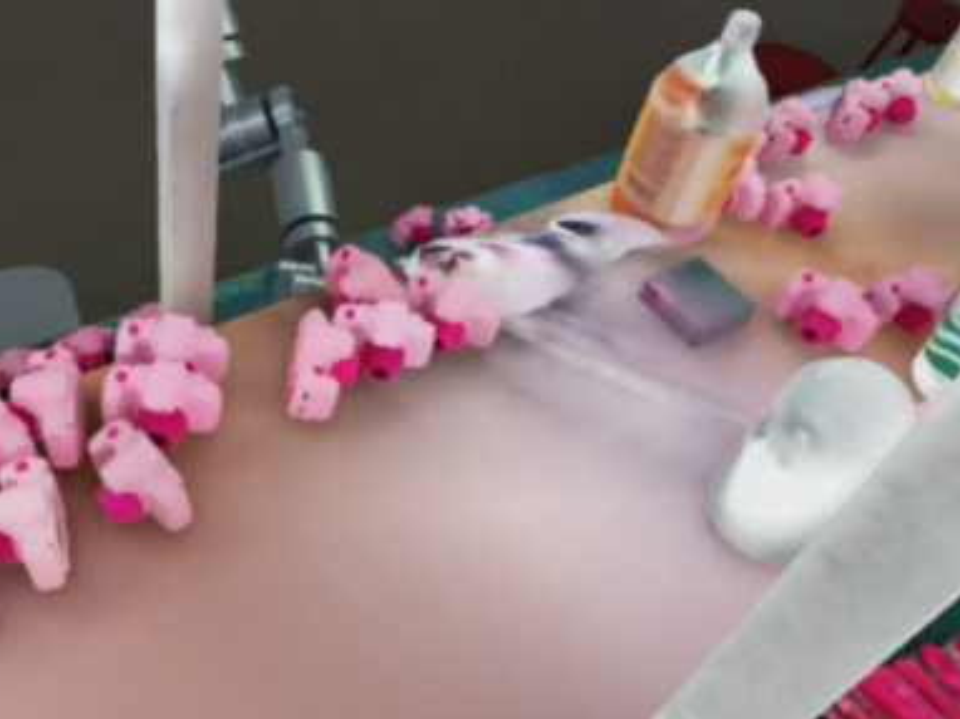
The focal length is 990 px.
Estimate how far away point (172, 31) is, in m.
0.58
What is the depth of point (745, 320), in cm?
85.8
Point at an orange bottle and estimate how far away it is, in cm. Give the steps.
Position in the image: (702, 167)
Endpoints: (649, 223), (727, 65)
Size in pixels = sqrt((727 - 649)^2 + (223 - 65)^2) = 176 px
Real size ≈ 15.0 cm
Depth = focal length * real size / size in pixels = 990 * 15.0 / 176 = 84.4 cm
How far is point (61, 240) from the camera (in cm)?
260.1
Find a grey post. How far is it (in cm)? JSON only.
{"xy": [192, 43], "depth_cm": 59.6}
